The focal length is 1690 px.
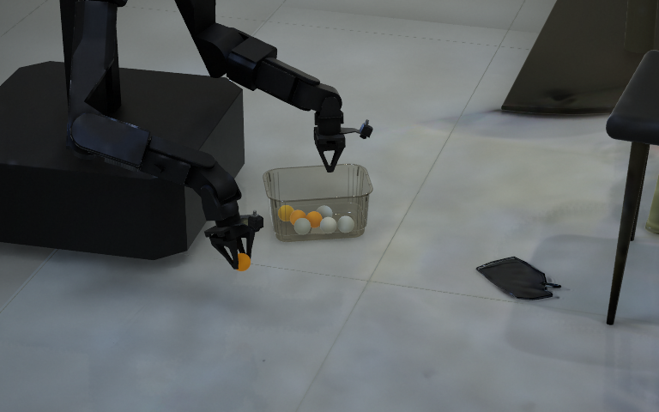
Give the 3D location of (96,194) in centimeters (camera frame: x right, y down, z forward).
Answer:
(-53.2, -2.6, 387.1)

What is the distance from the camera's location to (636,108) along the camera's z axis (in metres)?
3.56

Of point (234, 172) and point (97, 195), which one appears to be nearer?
point (97, 195)

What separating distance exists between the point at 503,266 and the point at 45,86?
4.124ft

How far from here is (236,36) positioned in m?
4.16

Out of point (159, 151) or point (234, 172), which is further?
point (234, 172)

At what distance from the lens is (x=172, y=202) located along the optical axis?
388.0cm

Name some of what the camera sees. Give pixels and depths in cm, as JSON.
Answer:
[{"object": "clear grey plastic tub", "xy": [306, 194], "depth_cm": 416.9}, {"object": "black chair", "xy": [637, 129], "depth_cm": 350.8}]

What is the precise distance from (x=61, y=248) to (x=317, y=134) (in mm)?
672

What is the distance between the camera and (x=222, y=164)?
4170 millimetres

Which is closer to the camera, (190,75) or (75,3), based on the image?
(75,3)

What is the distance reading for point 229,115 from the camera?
4.18m

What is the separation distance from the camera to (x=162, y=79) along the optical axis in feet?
14.21

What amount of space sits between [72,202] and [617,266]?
4.081ft

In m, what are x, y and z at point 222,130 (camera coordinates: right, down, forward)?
(-0.261, -0.183, 4.138)

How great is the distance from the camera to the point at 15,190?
391.9cm

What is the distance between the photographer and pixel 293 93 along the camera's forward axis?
408.8 cm

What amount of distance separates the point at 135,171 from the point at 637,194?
1.09m
